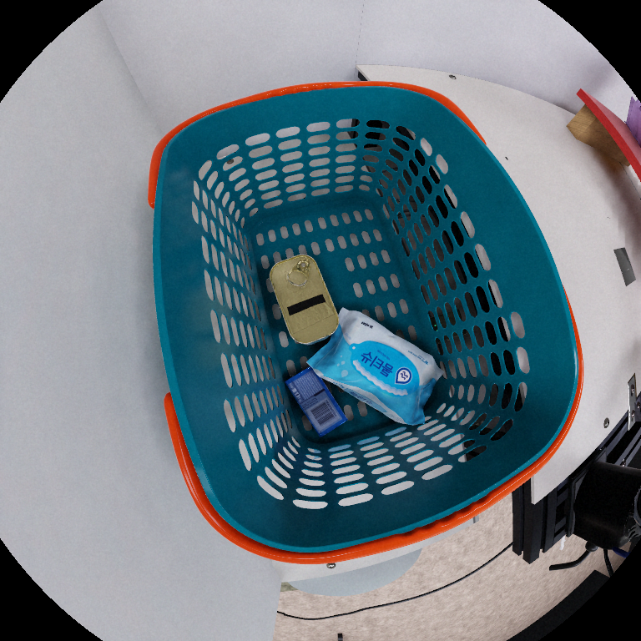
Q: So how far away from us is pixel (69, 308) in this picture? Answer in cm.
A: Approximately 11.3 cm.
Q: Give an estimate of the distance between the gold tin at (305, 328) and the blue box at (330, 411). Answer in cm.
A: Approximately 10.1 cm.
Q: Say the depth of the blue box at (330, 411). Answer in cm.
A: Approximately 29.8 cm.
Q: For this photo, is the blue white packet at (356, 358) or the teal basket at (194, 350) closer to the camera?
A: The teal basket.
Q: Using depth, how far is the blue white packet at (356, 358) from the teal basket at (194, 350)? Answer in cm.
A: Approximately 17.2 cm.
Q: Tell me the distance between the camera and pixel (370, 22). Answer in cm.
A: Approximately 19.1 cm.
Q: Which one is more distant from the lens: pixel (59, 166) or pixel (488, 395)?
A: Pixel (488, 395).
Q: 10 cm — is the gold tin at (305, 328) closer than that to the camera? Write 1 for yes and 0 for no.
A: 0
